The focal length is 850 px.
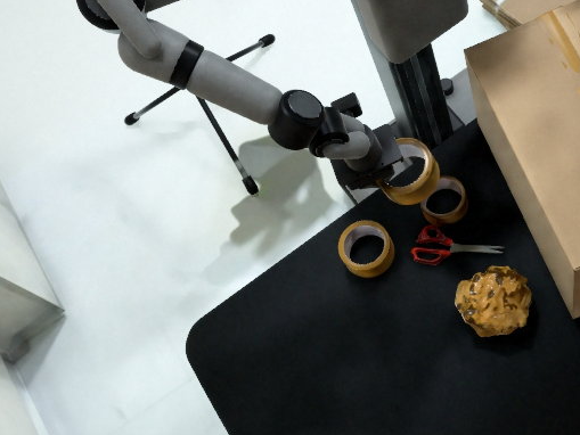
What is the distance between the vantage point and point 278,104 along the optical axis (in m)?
1.108

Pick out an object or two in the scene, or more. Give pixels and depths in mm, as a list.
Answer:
- brown packing tape roll [446,221]: 1508 mm
- red-handled scissors [472,247]: 1498 mm

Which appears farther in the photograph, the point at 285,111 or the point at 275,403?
the point at 275,403

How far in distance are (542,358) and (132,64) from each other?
0.815 m

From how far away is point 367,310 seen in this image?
4.983 feet

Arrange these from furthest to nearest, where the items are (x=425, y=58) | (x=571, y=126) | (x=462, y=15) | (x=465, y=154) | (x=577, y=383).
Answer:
1. (x=425, y=58)
2. (x=465, y=154)
3. (x=462, y=15)
4. (x=577, y=383)
5. (x=571, y=126)

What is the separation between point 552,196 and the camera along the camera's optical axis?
4.053 ft

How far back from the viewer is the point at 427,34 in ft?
4.818

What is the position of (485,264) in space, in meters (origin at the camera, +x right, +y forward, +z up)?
(0.344, 1.487, -0.083)

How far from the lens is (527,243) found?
1.480m

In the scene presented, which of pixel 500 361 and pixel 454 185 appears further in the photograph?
pixel 454 185

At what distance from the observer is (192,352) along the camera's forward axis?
158.8 centimetres

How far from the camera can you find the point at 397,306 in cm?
150.5

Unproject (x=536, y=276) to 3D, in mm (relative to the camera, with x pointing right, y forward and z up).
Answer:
(422, 1454, -101)

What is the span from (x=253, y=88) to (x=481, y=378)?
65.3 cm

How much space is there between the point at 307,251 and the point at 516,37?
541mm

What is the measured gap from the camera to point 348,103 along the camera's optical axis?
4.208 ft

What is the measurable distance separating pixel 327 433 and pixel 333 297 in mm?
242
